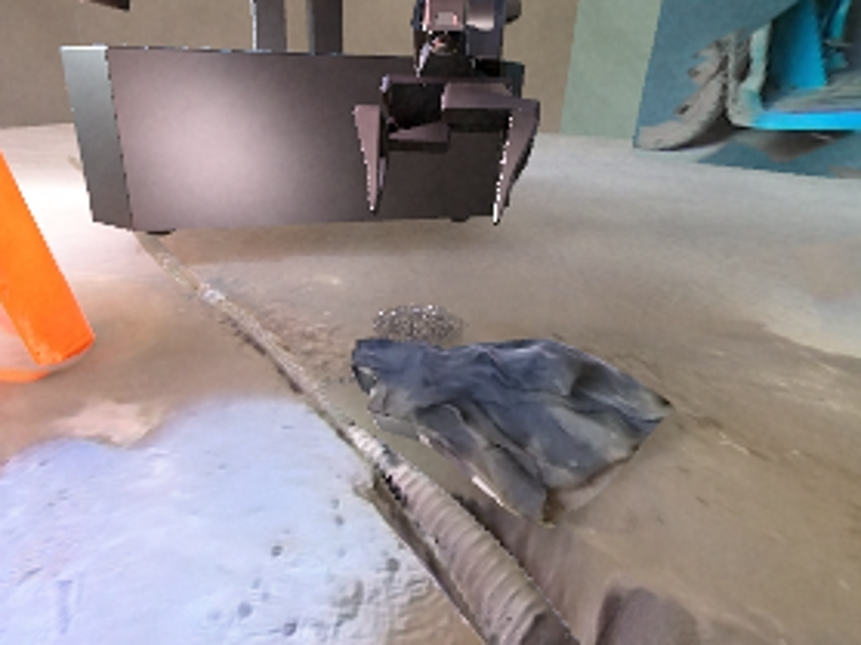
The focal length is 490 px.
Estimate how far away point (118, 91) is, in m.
0.55
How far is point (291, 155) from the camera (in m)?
0.62
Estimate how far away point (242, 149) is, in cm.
60.5
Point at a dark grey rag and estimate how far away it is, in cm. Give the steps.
Pixel: (572, 436)
Opposite edges: (405, 339), (616, 472)
Span in the image = √((616 − 405)² + (472 − 339)²) = 249 px
Physical span ≈ 16.5 cm
Distance = focal length × physical span ÷ span in the image = 490 × 16.5 ÷ 249 = 32.5 cm
